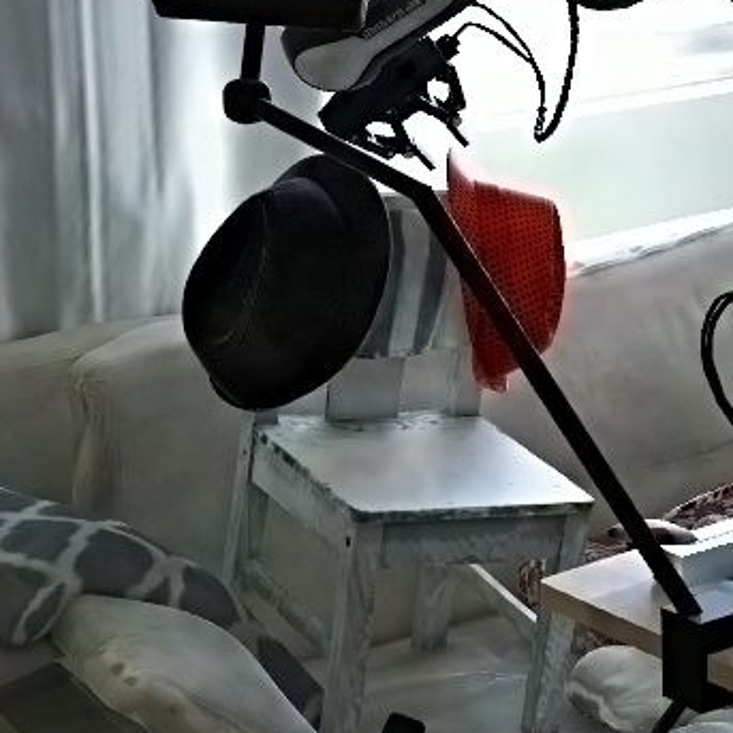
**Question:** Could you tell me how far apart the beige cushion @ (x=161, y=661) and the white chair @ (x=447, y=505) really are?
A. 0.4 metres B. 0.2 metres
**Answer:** A. 0.4 metres

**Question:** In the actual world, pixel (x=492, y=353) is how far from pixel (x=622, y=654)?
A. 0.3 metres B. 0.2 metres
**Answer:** A. 0.3 metres

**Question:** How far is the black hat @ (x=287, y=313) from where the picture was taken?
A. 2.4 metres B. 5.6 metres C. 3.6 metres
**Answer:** C. 3.6 metres

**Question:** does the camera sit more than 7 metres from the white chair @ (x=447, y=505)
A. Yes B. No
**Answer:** B. No

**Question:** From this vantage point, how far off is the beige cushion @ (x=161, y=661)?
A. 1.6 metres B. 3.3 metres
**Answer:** B. 3.3 metres

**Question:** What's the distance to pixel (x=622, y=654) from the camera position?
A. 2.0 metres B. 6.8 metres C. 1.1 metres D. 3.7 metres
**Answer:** D. 3.7 metres

